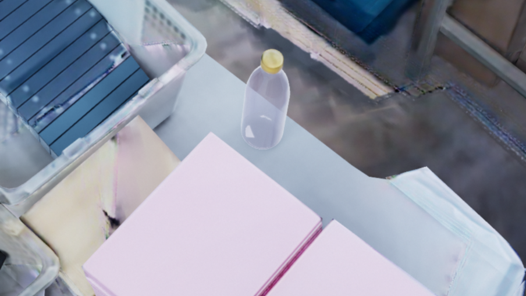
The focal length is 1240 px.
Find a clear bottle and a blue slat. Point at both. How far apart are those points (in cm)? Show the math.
Clear bottle: pixel (271, 119), depth ≈ 170.8 cm
Blue slat: pixel (73, 33), depth ≈ 179.7 cm
Difference across the image ≈ 31.8 cm
Depth difference = 179.7 − 170.8 = 8.9 cm
Total distance = √(difference across the image² + depth difference²) = √(31.8² + 8.9²) = 33.0 cm
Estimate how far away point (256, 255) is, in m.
1.300
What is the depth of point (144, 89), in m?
1.611
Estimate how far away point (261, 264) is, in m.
1.296
